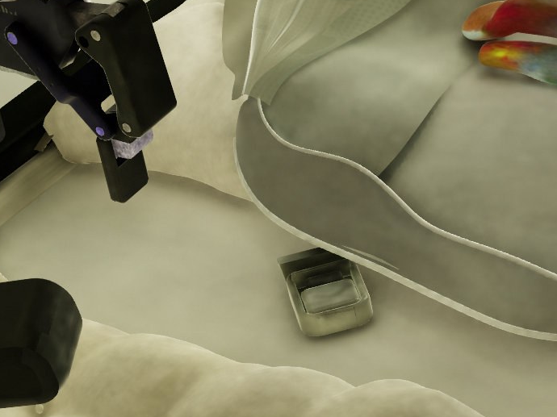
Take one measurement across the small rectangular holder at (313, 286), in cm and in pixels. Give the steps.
Real size ~ 4.0 cm
Edge pixels: (290, 301), (361, 277)
Size in pixels = sqrt((361 - 290)**2 + (301 - 277)**2) = 75 px
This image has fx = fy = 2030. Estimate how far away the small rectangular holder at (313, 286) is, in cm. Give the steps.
Depth = focal length * real size / size in pixels = 2030 * 4.0 / 75 = 108.3 cm
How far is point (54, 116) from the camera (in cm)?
124.7
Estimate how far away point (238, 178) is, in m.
1.171
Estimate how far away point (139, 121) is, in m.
0.899
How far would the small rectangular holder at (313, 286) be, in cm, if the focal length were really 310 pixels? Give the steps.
Depth = focal length * real size / size in pixels = 310 * 4.0 / 75 = 16.5 cm
